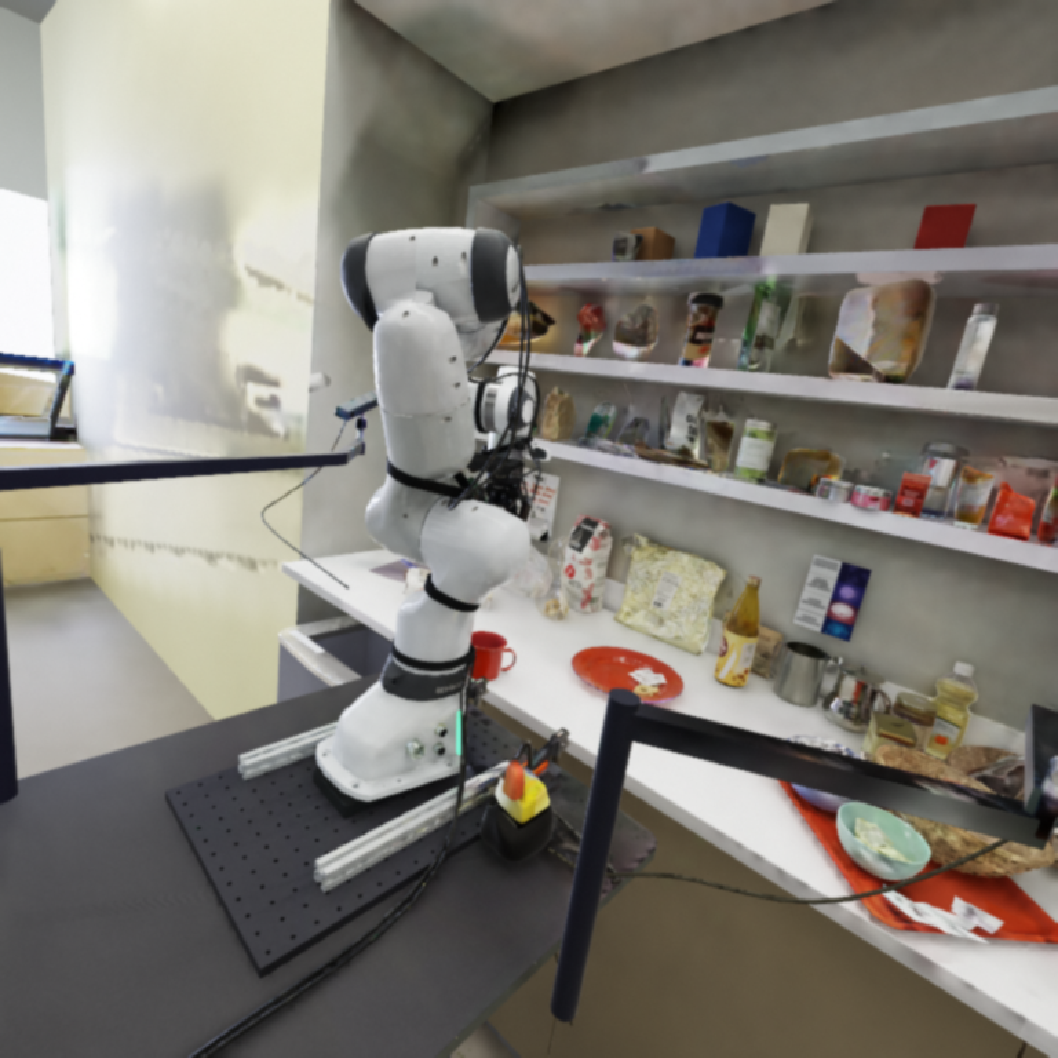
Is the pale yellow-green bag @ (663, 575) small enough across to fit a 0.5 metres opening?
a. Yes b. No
a. Yes
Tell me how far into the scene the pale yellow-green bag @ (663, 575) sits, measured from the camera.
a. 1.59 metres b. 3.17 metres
a. 1.59 metres
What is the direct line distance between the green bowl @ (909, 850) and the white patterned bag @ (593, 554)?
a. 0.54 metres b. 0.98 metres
b. 0.98 metres
